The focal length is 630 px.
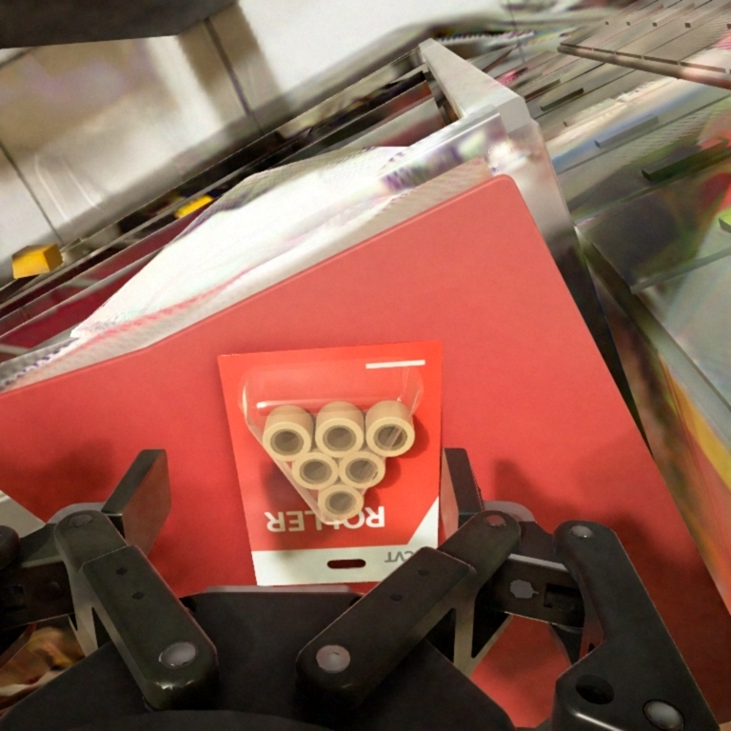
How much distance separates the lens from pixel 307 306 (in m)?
0.216

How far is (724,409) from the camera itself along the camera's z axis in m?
0.210

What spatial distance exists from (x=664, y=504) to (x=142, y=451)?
0.200m

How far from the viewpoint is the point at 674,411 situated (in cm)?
26.9

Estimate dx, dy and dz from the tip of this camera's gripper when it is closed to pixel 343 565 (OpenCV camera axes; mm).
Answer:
(8, 59, 81)

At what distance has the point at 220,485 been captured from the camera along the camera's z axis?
0.262m

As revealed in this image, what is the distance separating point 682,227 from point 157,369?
26.3 cm

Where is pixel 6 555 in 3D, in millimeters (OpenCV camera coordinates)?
(-77, 41, 135)

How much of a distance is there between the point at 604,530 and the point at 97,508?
12.3 centimetres

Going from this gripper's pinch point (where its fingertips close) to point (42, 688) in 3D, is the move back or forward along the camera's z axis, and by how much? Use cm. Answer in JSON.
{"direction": "back", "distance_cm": 9.9}

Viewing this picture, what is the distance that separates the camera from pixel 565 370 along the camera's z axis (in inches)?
8.78

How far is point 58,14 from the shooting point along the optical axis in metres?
0.569

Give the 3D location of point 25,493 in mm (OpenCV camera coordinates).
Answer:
(-147, 55, 272)

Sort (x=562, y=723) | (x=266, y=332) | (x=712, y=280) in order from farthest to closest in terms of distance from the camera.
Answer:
(x=712, y=280), (x=266, y=332), (x=562, y=723)

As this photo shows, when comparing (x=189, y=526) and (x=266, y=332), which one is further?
(x=189, y=526)

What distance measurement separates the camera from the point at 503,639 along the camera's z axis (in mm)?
302

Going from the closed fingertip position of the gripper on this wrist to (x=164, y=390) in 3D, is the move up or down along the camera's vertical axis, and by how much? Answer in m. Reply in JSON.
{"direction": "up", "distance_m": 0.021}

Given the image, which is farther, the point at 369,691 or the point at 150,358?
the point at 150,358

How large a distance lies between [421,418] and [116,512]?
0.117 metres

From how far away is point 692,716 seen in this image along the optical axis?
9.4cm

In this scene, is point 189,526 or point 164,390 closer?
point 164,390

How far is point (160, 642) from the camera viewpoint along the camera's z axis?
104mm

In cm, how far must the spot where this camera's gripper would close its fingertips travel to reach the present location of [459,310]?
7.1

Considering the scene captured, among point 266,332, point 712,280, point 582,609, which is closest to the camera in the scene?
point 582,609

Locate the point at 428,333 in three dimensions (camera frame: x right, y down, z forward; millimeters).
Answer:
(22, -11, 219)

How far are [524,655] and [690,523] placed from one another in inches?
5.33

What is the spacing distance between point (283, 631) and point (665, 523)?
0.652 ft
